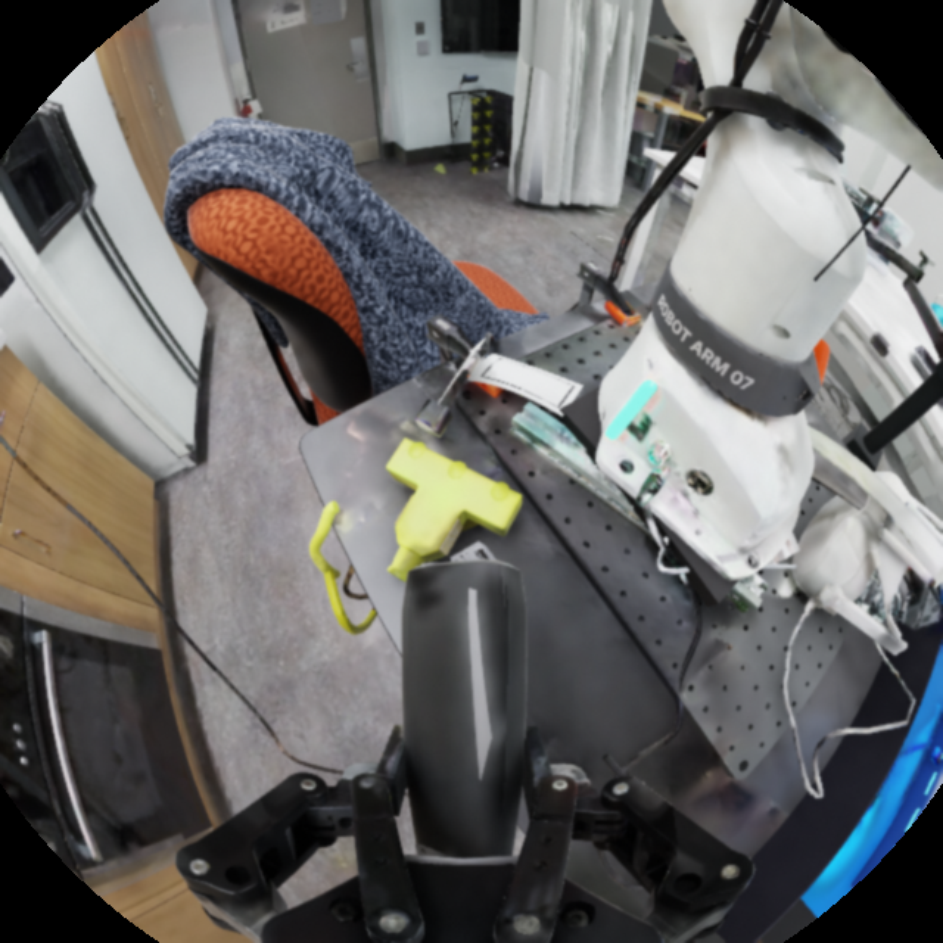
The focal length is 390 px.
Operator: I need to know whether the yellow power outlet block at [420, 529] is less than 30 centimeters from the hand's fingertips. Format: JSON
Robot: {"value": true}
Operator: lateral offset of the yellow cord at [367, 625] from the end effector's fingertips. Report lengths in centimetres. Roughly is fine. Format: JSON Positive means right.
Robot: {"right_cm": -12}
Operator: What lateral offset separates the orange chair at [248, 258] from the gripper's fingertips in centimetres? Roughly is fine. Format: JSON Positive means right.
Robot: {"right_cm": -20}
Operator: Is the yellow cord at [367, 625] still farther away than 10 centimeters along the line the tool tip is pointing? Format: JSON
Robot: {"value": true}
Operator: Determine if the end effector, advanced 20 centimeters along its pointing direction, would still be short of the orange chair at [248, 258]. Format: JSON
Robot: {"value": false}
